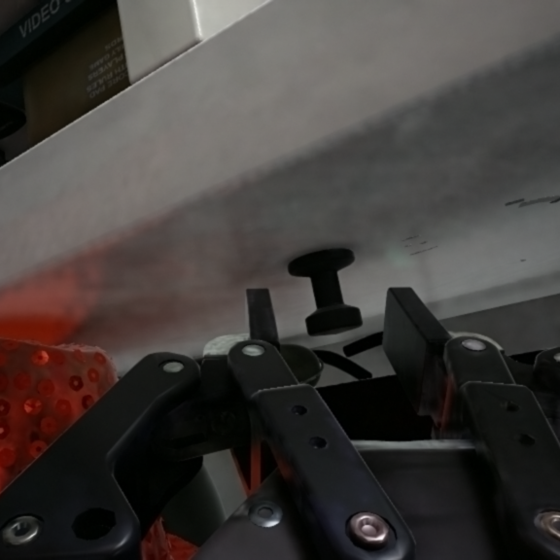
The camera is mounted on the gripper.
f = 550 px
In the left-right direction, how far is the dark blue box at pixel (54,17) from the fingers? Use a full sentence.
The sideways correction needed to align the end effector with the dark blue box at pixel (54,17) is 13 cm to the left.
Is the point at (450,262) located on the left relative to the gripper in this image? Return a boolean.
False
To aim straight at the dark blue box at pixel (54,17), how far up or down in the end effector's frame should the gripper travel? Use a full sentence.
In the tool frame, the dark blue box at pixel (54,17)'s up/down displacement from the approach line is 9 cm up.
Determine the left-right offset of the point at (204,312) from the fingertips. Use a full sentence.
With respect to the gripper tips, the lateral displacement of the point at (204,312) is 4 cm to the left.
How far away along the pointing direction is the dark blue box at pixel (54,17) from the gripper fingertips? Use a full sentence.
The approach depth from the fingertips to the dark blue box at pixel (54,17) is about 18 cm.
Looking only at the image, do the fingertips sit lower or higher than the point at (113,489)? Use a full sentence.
In the image, the fingertips appear higher than the point at (113,489).
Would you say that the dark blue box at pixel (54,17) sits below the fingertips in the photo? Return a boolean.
False.
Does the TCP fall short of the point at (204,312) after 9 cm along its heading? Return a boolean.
False
